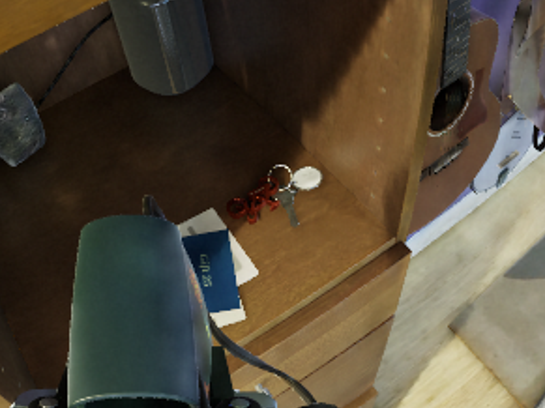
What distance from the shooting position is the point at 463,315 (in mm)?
1652

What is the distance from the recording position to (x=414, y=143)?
438 mm

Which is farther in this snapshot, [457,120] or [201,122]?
[457,120]

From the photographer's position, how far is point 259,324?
0.492 meters

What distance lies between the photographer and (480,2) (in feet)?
3.794

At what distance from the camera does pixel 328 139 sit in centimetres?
55.3

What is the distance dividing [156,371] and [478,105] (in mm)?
1001

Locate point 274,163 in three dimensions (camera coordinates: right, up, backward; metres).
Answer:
(0.002, 0.040, -0.596)

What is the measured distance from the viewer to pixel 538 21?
3.598ft

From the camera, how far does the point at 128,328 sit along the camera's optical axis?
145mm

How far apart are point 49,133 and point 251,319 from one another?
1.081ft

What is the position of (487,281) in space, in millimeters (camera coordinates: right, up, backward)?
(650, -234, -1722)

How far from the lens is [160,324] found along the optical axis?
0.488 feet

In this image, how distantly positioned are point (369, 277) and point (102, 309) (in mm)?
400

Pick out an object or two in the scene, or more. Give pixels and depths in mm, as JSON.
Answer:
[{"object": "string instrument", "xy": [536, 4], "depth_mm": 1057}, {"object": "brown wooden furniture", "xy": [287, 352], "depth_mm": 519}, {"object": "keys", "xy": [311, 173], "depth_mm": 581}, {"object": "dark grey container", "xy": [173, 12], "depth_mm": 579}]

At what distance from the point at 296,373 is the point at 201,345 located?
431mm
